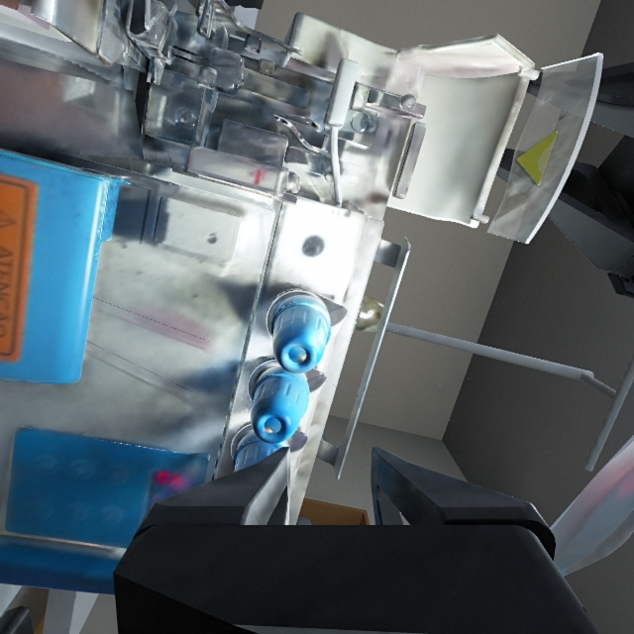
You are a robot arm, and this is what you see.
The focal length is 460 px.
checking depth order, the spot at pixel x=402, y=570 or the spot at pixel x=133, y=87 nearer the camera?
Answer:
The spot at pixel x=402, y=570.
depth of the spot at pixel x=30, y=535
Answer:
7.8 in.
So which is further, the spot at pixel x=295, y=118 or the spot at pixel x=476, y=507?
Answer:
The spot at pixel x=295, y=118.
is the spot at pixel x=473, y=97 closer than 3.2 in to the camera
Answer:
No.
